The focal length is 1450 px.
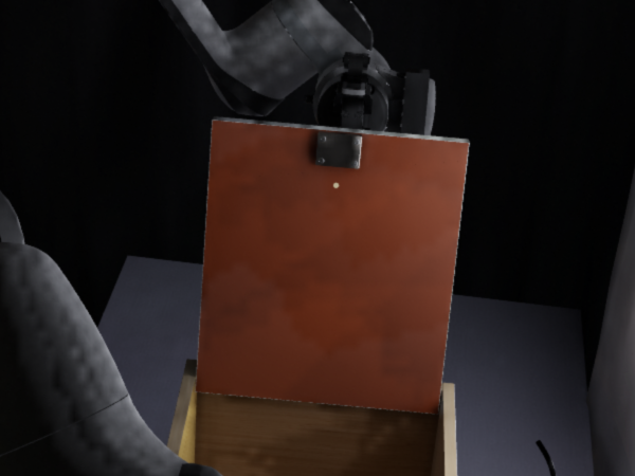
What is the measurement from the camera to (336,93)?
1.499m

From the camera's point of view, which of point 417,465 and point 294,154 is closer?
point 294,154

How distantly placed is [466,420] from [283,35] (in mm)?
492

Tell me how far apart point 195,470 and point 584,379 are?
3.406 ft

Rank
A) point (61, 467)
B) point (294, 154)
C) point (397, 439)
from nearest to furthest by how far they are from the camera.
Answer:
point (61, 467) < point (294, 154) < point (397, 439)

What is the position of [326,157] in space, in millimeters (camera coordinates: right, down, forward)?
(8, -73, 1306)

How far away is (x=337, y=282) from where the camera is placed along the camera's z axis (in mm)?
1350

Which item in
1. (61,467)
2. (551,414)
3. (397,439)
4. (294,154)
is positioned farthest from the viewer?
(551,414)

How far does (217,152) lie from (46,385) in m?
0.566

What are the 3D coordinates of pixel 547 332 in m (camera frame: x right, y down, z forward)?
(0.293, 0.120, 1.841)

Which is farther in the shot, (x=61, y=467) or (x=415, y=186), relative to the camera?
(x=415, y=186)

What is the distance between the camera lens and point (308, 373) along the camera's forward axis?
1.381 meters

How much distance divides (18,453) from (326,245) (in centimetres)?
60.5

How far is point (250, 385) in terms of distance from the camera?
1387 millimetres

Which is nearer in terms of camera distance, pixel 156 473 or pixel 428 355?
pixel 156 473

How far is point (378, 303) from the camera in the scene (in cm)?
135.5

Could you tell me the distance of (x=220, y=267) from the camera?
1.350 meters

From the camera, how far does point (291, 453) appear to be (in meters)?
1.450

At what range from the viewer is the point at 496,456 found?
1633 mm

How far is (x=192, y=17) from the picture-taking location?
5.000 feet

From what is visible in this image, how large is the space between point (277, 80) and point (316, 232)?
0.321 metres

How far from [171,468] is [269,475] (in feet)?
2.215

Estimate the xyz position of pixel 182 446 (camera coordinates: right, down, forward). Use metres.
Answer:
(-0.123, 0.190, 1.324)
